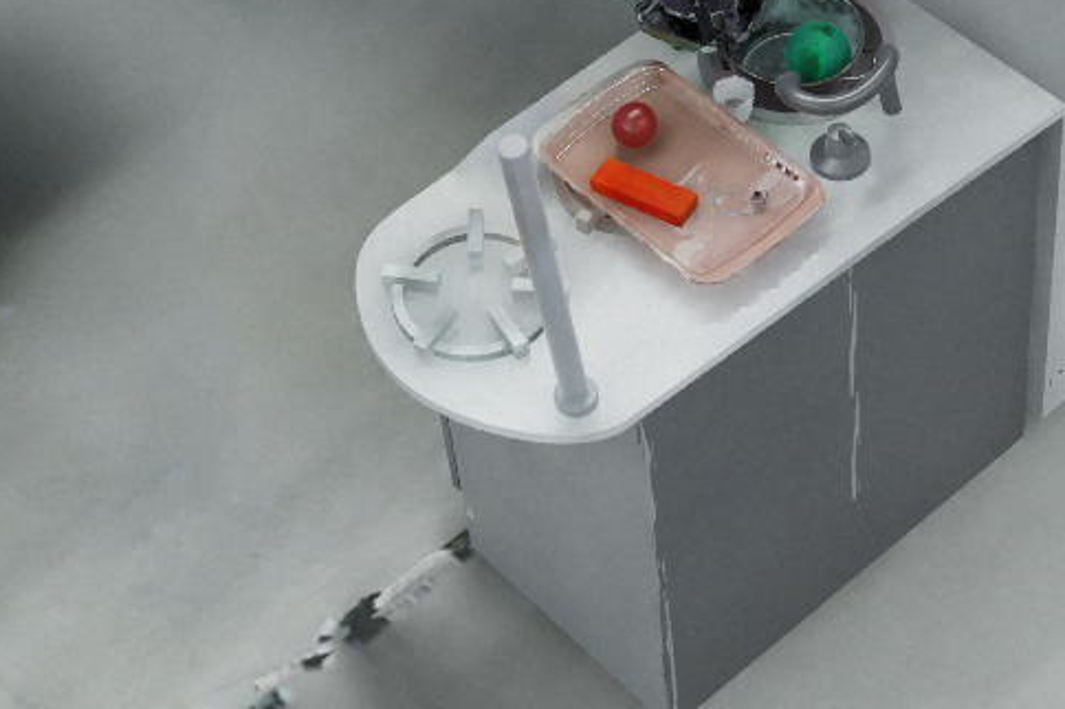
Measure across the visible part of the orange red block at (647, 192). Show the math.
Real span ≈ 9.0 cm
Opposite edges: (596, 171), (692, 212)
Span in pixels = √((692 - 596)² + (212 - 171)²) = 104 px
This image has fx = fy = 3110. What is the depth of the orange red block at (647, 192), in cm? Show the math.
Depth = focal length × real span / span in pixels = 3110 × 9.0 / 104 = 269.1 cm
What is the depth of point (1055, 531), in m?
2.92
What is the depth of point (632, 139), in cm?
257.1
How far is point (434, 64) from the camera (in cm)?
338.3
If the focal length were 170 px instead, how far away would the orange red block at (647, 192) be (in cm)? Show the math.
Depth = focal length × real span / span in pixels = 170 × 9.0 / 104 = 14.7 cm
